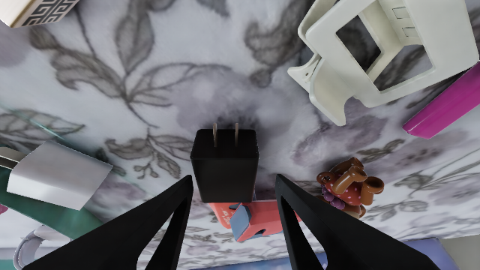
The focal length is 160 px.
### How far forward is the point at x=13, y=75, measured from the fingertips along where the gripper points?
0.7 centimetres.

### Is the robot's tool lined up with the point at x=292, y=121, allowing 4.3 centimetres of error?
No.

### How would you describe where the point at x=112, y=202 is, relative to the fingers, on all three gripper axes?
Left 13.7 centimetres / down 6.6 centimetres / forward 4.4 centimetres.

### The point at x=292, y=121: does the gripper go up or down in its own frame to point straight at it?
Up.

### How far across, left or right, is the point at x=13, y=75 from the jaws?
Left 12.0 centimetres.

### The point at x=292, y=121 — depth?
11.3 centimetres.

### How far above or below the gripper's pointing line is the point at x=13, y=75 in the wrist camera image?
Up 7.1 centimetres.

